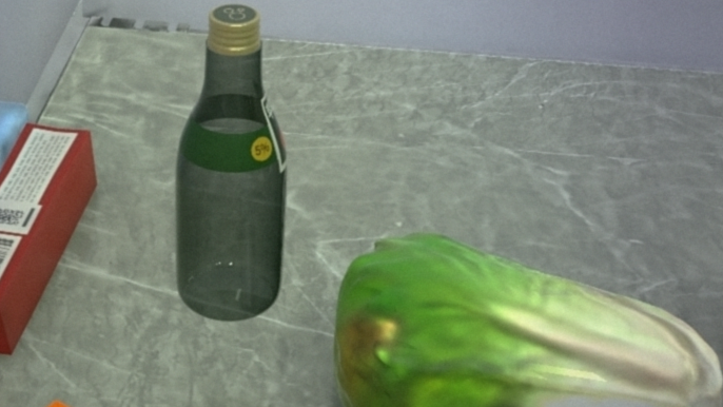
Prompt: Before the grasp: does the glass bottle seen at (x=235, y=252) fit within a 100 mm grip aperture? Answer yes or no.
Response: yes

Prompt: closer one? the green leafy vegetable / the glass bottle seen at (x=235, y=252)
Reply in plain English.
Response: Pretty sure it's the green leafy vegetable.

